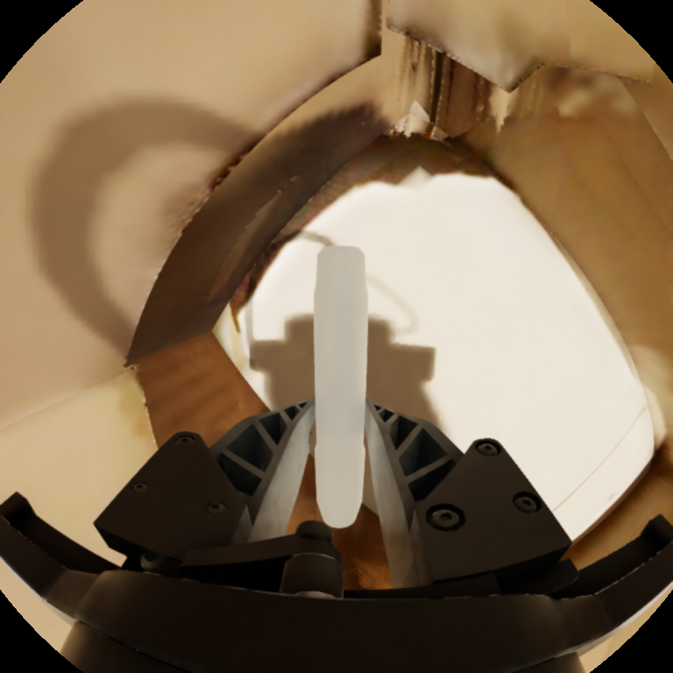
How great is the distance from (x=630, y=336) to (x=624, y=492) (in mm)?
232

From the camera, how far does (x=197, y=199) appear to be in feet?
0.228

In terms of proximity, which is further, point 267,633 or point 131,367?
point 131,367

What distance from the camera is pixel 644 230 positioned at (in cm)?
9.6

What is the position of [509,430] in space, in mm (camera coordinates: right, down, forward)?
(156, 85, 220)

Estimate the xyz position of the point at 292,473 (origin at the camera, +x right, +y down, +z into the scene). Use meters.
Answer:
(-0.012, 0.037, 0.072)

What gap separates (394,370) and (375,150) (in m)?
0.181

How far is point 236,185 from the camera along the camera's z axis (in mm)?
127

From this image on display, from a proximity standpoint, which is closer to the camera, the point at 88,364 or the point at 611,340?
the point at 88,364

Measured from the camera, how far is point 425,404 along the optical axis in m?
0.229

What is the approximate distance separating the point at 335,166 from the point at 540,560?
0.782 ft

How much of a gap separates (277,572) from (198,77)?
8.5cm

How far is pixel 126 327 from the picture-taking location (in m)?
0.080

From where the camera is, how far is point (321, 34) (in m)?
0.044

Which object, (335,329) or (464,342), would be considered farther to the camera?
(464,342)

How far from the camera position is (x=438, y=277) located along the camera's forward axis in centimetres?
21.1

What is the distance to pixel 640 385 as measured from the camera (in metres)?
0.188
